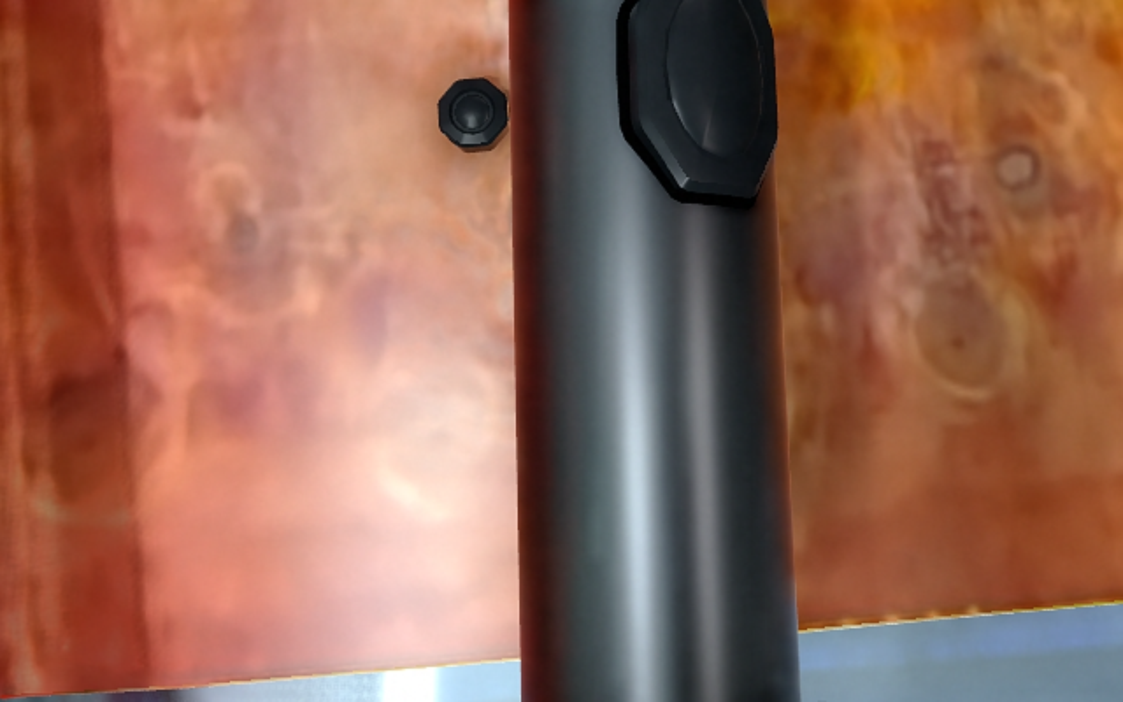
the small black cap depth value (cm) ... 24.2
breadth of the small black cap (cm) ... 1.4
